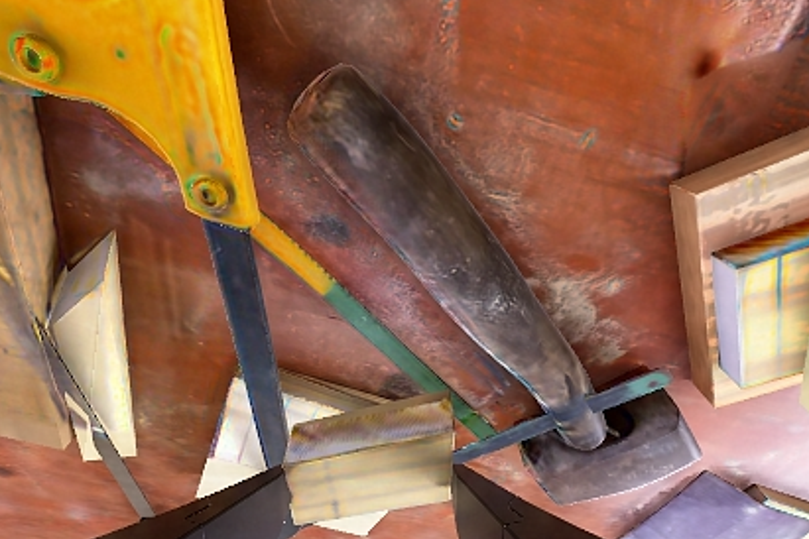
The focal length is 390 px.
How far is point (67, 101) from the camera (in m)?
0.159
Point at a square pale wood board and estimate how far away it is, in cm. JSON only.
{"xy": [804, 181], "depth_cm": 15.7}
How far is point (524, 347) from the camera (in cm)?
17.2
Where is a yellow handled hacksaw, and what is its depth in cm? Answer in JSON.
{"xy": [166, 42], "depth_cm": 10.7}
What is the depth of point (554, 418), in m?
0.201
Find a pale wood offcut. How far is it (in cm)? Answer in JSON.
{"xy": [355, 479], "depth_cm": 12.8}
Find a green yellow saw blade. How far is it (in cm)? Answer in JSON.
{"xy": [347, 307], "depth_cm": 20.5}
